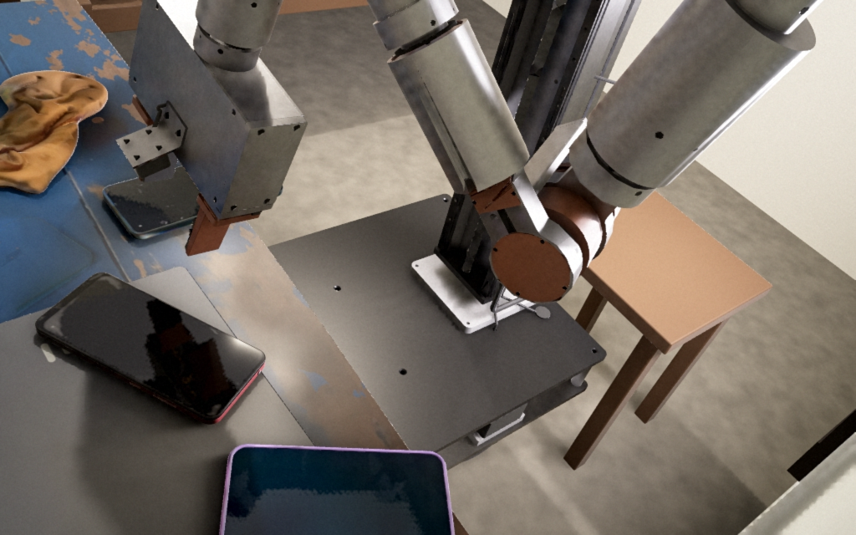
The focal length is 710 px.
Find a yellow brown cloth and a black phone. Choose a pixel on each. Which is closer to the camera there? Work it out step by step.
Yellow brown cloth: pixel (57, 109), depth ≈ 74.4 cm
Black phone: pixel (147, 357), depth ≈ 54.7 cm
Depths: 54.7 < 74.4
Closer: black phone
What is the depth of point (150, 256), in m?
0.660
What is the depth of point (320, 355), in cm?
62.0
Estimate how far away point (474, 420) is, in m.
1.066
